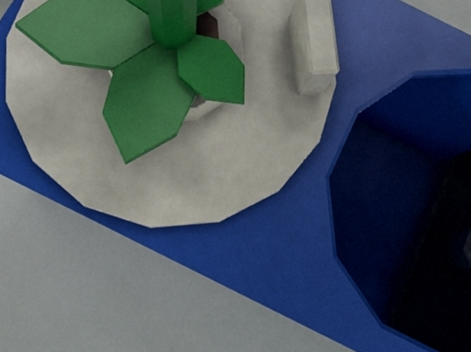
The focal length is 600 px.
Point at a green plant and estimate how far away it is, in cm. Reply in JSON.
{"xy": [173, 32], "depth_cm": 15.4}
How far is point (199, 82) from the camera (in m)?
0.158
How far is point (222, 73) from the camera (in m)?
0.159
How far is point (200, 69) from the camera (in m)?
0.160
